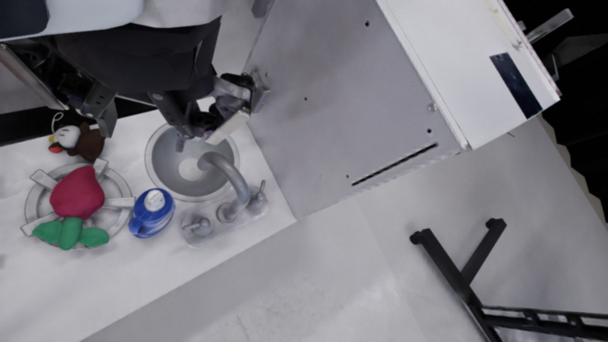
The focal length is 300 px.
### need distance the tap spout near (226, 164) to point (282, 153)
[a] 16 cm
[b] 41 cm
[c] 26 cm
[a] 16 cm

### depth of the blue bottle near (145, 223)
[a] 41 cm
[b] 21 cm
[c] 81 cm
[d] 158 cm
[a] 41 cm

### Distance from the flat rectangular panel near (266, 16) to the pink beet near (76, 190)?
[a] 21 cm
[b] 106 cm
[c] 62 cm
[d] 36 cm
[d] 36 cm

